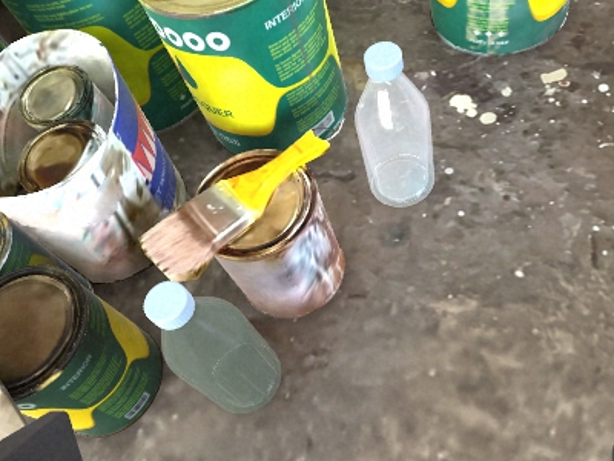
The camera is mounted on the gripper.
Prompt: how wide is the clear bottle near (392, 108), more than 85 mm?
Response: No.

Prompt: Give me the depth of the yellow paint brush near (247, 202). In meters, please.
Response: 0.474 m.

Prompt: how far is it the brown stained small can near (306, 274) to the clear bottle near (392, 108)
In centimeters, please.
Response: 16.0 cm.

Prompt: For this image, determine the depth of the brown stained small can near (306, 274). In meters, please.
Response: 0.516 m.

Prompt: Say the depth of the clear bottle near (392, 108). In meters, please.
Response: 0.506 m.

